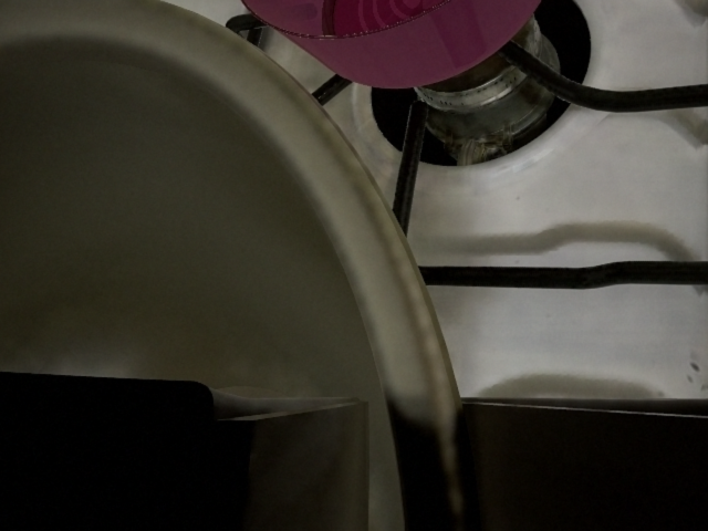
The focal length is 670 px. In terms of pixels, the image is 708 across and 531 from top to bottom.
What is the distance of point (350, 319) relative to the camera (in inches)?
5.86

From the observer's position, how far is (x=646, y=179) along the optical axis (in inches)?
9.82

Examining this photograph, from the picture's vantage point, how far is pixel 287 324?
0.546 feet

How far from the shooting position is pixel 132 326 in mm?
182

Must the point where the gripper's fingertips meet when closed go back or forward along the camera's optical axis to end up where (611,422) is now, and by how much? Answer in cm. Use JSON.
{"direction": "back", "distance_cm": 5.6}

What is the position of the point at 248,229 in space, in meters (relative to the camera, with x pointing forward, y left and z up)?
(0.153, 0.024, 0.008)

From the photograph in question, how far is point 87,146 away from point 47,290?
0.052 m

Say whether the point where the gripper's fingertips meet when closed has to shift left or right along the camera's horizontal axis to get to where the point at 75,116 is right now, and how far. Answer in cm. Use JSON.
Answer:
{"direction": "left", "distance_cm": 5.9}

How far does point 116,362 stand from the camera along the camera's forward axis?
0.606 ft

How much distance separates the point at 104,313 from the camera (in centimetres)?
18.0

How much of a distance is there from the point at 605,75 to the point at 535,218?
67mm

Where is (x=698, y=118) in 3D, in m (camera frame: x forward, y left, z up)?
(0.249, -0.130, 0.055)

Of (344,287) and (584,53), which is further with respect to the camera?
(584,53)

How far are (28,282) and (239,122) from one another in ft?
0.333

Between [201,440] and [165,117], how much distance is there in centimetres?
9.2

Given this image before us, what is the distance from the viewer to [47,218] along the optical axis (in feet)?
0.523

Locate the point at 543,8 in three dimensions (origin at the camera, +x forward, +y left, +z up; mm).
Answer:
(367, -105, 142)

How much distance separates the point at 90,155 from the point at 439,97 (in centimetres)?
18.0

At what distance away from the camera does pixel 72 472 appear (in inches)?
1.22

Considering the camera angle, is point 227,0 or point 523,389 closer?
point 523,389

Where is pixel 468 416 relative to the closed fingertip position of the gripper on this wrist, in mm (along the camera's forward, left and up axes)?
(-24, -4, 7)

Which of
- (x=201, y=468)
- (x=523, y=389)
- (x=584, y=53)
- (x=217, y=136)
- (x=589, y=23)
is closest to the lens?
(x=201, y=468)

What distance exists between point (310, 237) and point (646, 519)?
11.7 centimetres

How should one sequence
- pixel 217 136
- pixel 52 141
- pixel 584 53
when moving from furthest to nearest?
pixel 584 53 → pixel 52 141 → pixel 217 136

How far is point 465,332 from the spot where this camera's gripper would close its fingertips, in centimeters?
17.9

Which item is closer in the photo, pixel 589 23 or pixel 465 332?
pixel 465 332

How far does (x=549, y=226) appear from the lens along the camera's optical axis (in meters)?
0.259
